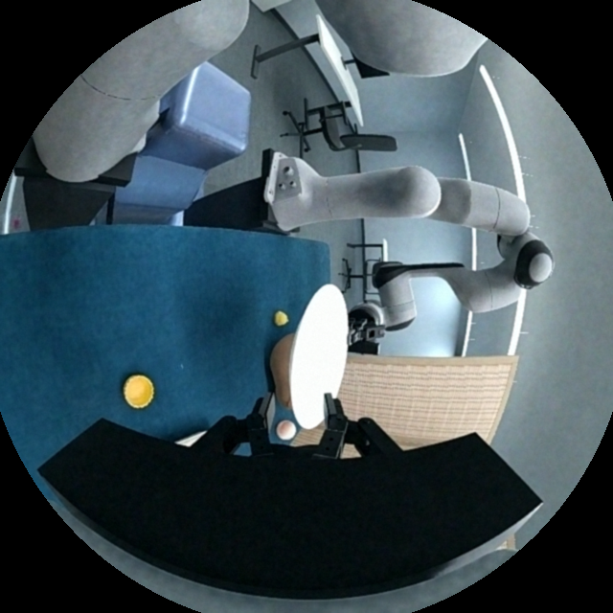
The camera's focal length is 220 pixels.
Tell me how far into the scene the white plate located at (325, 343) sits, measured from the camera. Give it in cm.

33.7 centimetres or so.

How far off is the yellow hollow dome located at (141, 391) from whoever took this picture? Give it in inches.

The depth is 9.6 inches.

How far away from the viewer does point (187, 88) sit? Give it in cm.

21.0 centimetres, roughly.

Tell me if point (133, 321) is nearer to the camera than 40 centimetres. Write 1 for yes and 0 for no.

1

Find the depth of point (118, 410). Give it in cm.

Roughly 20.8 centimetres from the viewpoint.

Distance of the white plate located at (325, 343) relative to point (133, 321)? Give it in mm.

Around 285 millimetres.

